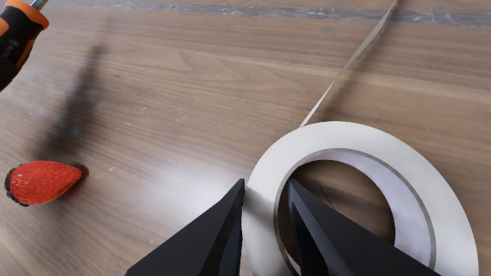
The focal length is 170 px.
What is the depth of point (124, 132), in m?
0.20
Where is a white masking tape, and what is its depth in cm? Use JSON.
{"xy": [438, 227], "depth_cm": 8.6}
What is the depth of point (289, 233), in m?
0.13
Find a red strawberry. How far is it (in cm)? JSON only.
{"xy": [48, 182], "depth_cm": 16.3}
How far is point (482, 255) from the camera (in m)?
0.10
